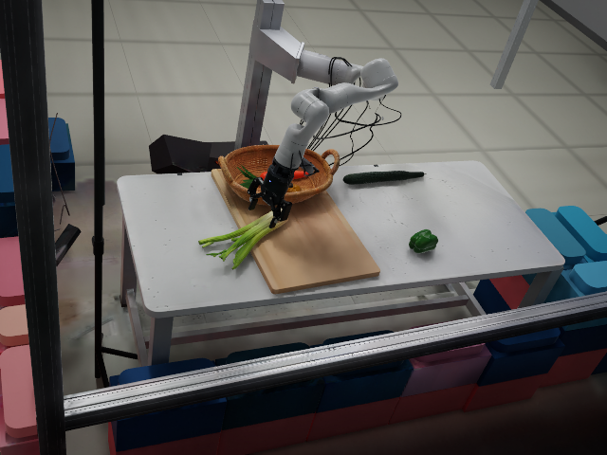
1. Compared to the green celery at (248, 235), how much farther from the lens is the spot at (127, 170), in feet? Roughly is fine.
4 ft.
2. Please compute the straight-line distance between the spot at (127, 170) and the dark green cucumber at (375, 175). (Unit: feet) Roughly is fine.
It's about 4 ft.
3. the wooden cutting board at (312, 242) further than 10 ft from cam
no
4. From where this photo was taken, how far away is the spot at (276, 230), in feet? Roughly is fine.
The spot at (276, 230) sits about 7 ft away.
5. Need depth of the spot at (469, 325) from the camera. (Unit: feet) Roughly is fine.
Depth: 7 ft.
